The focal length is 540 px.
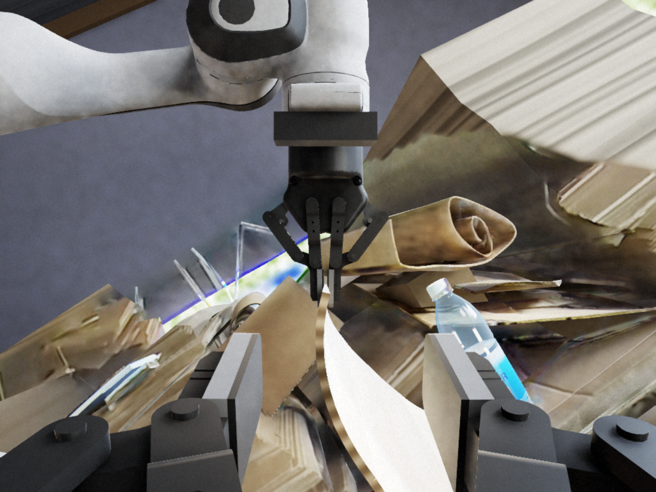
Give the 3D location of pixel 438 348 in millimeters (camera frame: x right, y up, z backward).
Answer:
(26, -25, -130)

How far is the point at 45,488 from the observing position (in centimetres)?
8.0

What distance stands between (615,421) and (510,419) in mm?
19

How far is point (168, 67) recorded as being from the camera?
1.970 feet

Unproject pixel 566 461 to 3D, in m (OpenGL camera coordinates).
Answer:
(0.041, -0.037, -0.094)

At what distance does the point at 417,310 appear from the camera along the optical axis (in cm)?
90.3

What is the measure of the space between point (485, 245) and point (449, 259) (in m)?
0.072

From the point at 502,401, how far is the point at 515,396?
26.70 inches

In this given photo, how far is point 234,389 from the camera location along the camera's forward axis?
0.110 meters

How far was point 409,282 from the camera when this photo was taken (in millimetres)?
877

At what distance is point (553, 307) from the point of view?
89.4cm

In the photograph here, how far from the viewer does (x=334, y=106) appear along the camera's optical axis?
46.5 cm

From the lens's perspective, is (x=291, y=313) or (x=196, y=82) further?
(x=291, y=313)

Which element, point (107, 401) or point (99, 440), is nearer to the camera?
point (99, 440)

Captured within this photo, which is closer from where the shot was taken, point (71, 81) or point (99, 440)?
point (99, 440)

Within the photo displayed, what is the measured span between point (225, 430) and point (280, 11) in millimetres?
460

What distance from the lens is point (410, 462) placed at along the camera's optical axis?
10.15 inches
